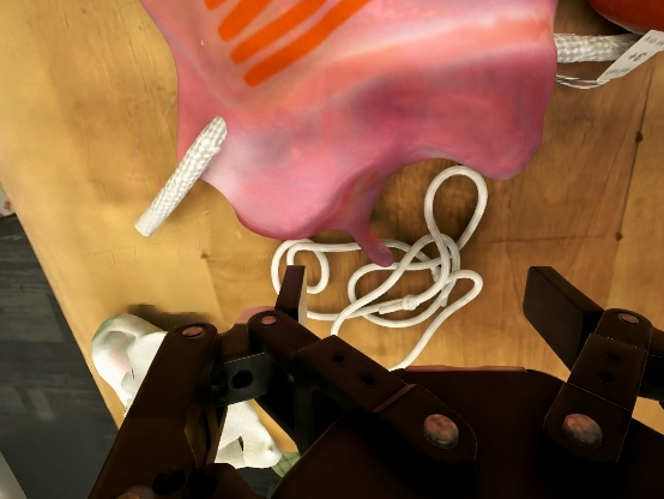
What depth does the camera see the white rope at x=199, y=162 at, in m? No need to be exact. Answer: 0.24
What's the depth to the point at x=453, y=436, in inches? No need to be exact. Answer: 3
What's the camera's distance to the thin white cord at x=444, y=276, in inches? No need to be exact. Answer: 11
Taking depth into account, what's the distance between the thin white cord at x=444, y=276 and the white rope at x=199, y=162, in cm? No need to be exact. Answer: 17
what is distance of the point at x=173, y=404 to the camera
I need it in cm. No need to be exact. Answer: 8
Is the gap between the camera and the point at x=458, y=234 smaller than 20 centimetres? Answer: no
